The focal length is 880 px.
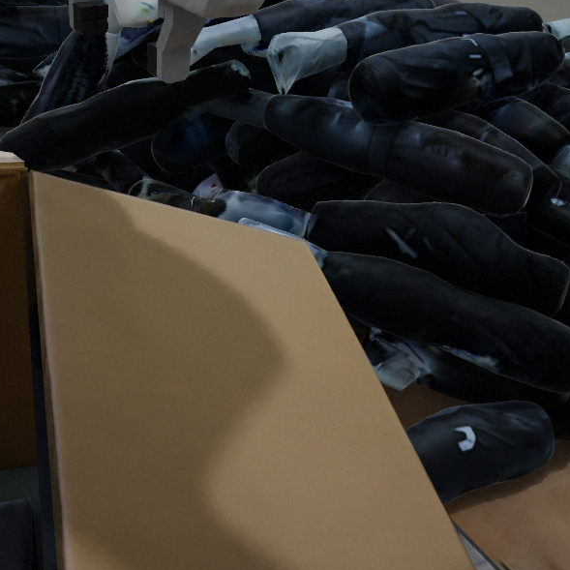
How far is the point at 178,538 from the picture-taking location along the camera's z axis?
328 millimetres

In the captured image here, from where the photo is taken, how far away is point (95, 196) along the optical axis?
20.07 inches

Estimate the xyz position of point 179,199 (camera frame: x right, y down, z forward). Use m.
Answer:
(-0.096, -0.077, 0.795)

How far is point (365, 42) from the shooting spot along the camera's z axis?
0.759 meters

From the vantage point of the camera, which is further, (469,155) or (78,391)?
(469,155)

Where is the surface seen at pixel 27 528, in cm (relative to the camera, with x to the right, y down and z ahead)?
(-15.6, 14.8, 52.9)

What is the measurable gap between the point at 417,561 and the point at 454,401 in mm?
375

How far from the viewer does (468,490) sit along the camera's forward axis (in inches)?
25.38

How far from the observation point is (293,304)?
0.510m

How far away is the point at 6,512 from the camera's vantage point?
1.759 feet

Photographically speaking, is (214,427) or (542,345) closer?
(214,427)

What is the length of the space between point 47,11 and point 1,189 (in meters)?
0.570

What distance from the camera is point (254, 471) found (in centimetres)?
37.7

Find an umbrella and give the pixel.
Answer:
[397,297]

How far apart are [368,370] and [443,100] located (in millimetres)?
327

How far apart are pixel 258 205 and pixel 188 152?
0.107 metres

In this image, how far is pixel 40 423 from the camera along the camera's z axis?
345 millimetres
